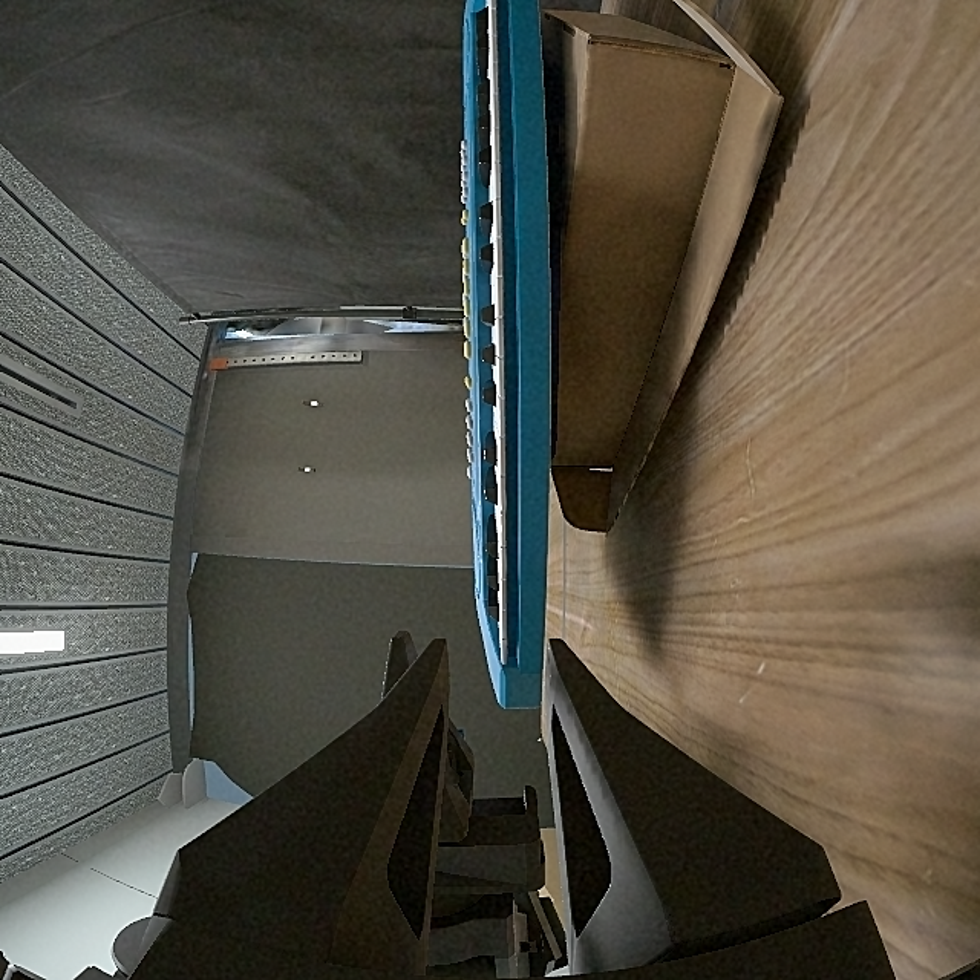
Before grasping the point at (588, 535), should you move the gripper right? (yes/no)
yes
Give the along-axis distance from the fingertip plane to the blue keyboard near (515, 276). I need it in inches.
5.0
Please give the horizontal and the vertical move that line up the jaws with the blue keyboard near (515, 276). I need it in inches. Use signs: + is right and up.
(0.3, 3.1)
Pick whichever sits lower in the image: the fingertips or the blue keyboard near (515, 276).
the fingertips
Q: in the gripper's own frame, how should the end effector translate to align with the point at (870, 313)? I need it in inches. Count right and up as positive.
(3.6, 3.2)
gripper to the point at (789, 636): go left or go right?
right
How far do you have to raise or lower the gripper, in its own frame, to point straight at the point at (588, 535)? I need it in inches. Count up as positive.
-5.7
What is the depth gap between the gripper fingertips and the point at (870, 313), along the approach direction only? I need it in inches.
0.8
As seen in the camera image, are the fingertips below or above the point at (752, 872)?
above
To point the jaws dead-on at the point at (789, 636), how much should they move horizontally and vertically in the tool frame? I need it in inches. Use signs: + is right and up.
(3.5, -0.6)
